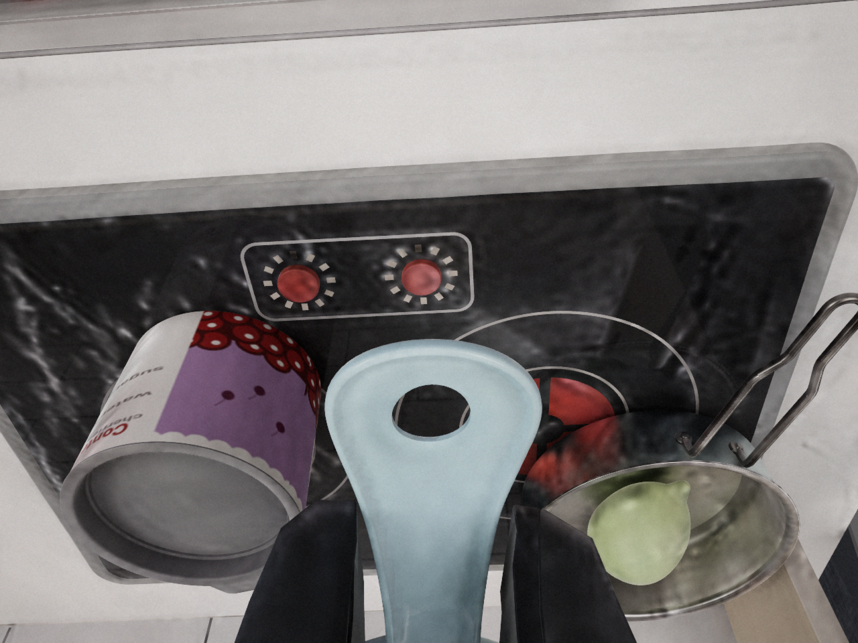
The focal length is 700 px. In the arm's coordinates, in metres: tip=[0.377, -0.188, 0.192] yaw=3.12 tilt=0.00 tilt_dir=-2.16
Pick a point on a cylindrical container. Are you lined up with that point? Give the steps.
Cylindrical container: at (250, 396)
Spot straight below the gripper: (429, 216)
Gap right in the image ≈ -0.050 m
Gap up in the image ≈ -0.038 m
Image right, in the arm's axes = (cos(yaw), sin(yaw)) = (cos(3.12), sin(3.12)) = (-1.000, 0.022)
Image up, in the arm's axes = (-sin(yaw), cos(yaw)) = (-0.022, -1.000)
Move = gap right * image right + gap up * image up = -0.050 * (-1.000, 0.022) + (-0.038) * (-0.022, -1.000) = (0.051, 0.037) m
Goal = tip + move = (0.377, -0.188) + (0.051, 0.037) = (0.428, -0.151) m
Length of the move = sqrt(0.051^2 + 0.037^2) = 0.063 m
Lined up (within 0.02 m)? 0.063 >= 0.02, so no
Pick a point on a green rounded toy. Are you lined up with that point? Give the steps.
Green rounded toy: at (646, 548)
Spot straight below the gripper: (429, 216)
Gap right in the image ≈ 0.076 m
Gap up in the image ≈ -0.115 m
Image right, in the arm's axes = (cos(yaw), sin(yaw)) = (cos(3.12), sin(3.12)) = (-1.000, 0.022)
Image up, in the arm's axes = (-sin(yaw), cos(yaw)) = (-0.022, -1.000)
Move = gap right * image right + gap up * image up = 0.076 * (-1.000, 0.022) + (-0.115) * (-0.022, -1.000) = (-0.073, 0.117) m
Goal = tip + move = (0.377, -0.188) + (-0.073, 0.117) = (0.304, -0.071) m
Length of the move = sqrt((-0.073)^2 + 0.117^2) = 0.138 m
Lined up (within 0.02 m)? 0.138 >= 0.02, so no
